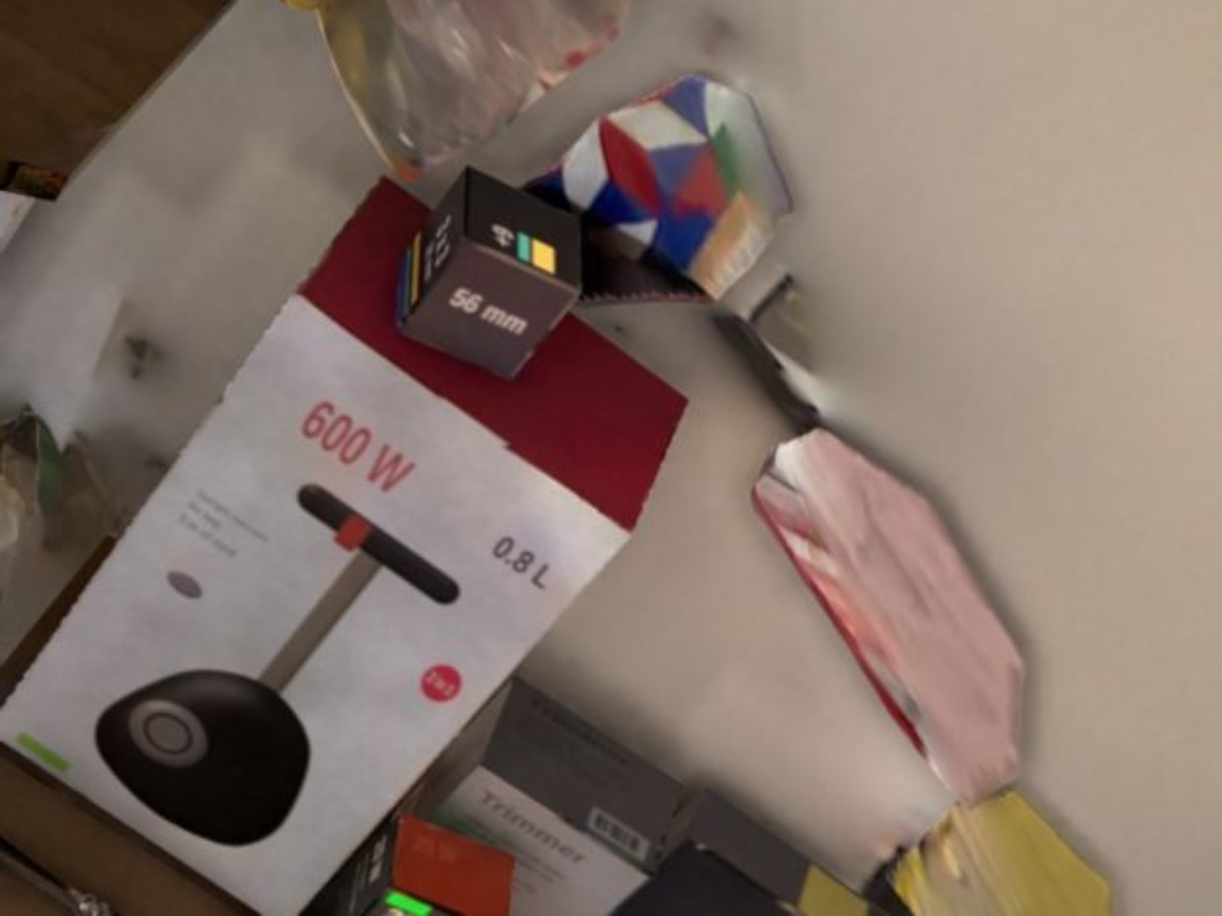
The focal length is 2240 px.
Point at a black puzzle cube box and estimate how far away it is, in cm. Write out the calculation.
Pixel: (501, 244)
Endpoints: (452, 355), (529, 195)
Size in the image = √((529 − 452)² + (355 − 195)²) = 178 px
True size ≈ 8.3 cm
Distance from the camera = focal length × true size / size in the image = 2240 × 8.3 / 178 = 104.4 cm
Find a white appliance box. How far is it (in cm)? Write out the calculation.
Pixel: (418, 538)
Endpoints: (182, 450), (501, 683)
Size in the image = √((501 − 182)² + (683 − 450)²) = 395 px
True size ≈ 19.1 cm
Distance from the camera = focal length × true size / size in the image = 2240 × 19.1 / 395 = 108.3 cm
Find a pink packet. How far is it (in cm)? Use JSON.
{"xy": [887, 538], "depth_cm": 115.2}
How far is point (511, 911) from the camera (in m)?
1.25
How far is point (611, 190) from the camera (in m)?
1.10
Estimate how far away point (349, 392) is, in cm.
103.3
